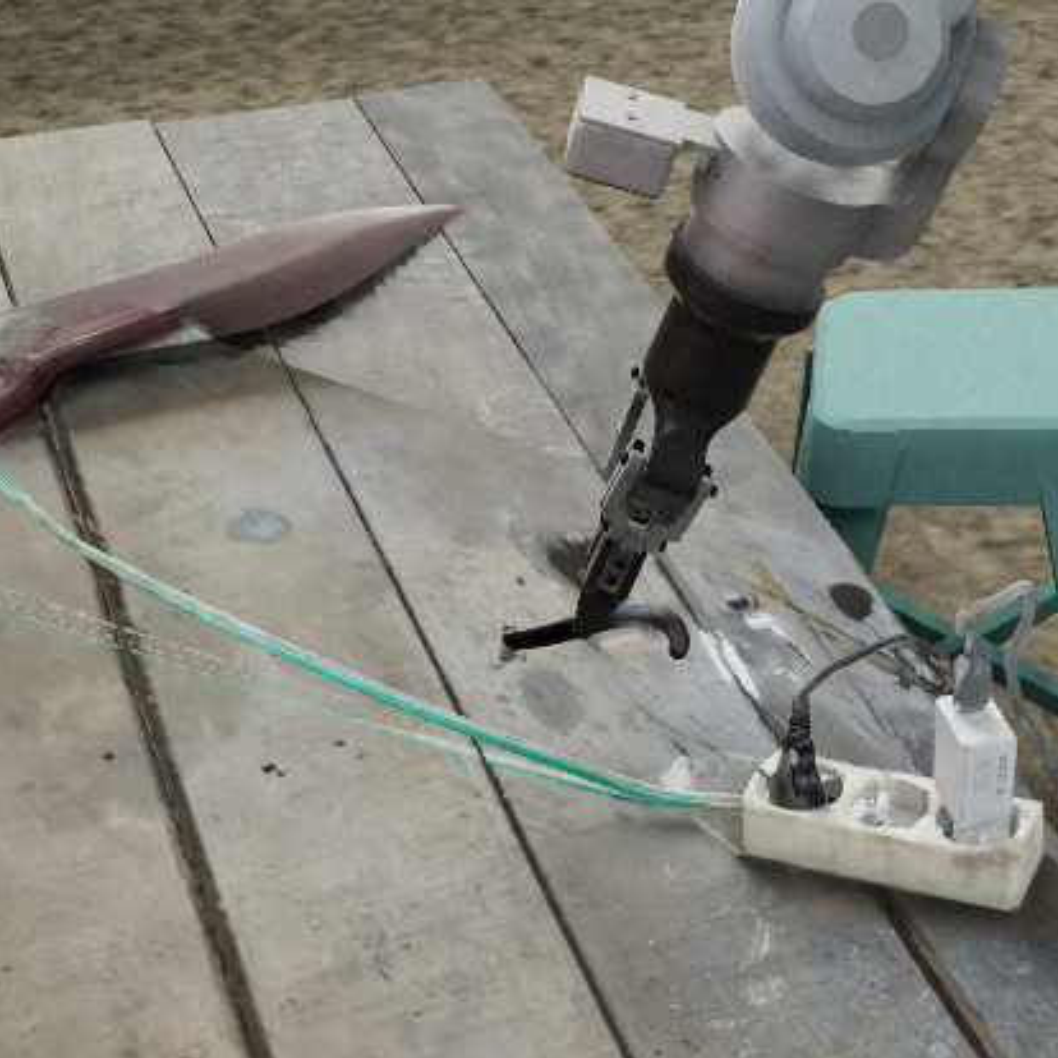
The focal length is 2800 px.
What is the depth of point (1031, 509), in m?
2.732
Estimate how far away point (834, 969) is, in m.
1.224
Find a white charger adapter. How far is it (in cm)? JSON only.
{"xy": [977, 790], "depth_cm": 123.0}
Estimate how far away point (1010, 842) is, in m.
1.243
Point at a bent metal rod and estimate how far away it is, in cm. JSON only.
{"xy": [678, 642], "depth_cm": 125.0}
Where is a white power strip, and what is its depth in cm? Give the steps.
Position in the image: (862, 801)
Opposite edges: (743, 798), (1039, 857)
Apparent size = sqrt((1039 - 743)**2 + (857 - 798)**2) = 302 px
Physical size ~ 13.6 cm
Distance = focal length * physical size / apparent size = 2800 * 13.6 / 302 = 126.1 cm
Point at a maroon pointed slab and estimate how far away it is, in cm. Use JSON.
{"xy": [231, 300], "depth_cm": 174.3}
